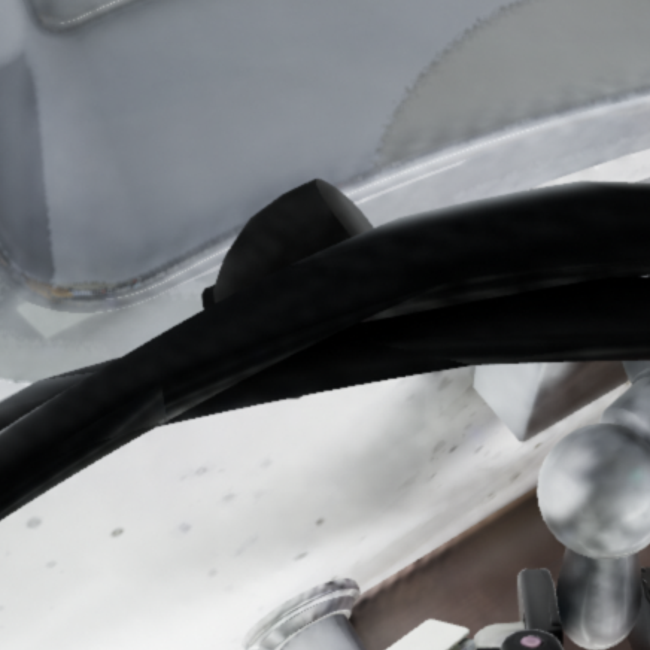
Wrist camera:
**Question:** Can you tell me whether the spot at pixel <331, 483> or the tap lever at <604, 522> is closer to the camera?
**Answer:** tap lever at <604, 522>

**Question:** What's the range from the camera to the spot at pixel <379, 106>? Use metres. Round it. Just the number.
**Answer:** 0.09

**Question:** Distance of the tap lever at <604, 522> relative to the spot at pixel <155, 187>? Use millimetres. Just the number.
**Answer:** 85

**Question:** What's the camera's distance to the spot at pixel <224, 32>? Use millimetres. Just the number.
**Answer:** 104

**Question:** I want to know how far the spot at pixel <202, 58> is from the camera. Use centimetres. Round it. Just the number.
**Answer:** 10

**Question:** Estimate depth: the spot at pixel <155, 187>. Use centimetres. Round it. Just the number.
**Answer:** 9

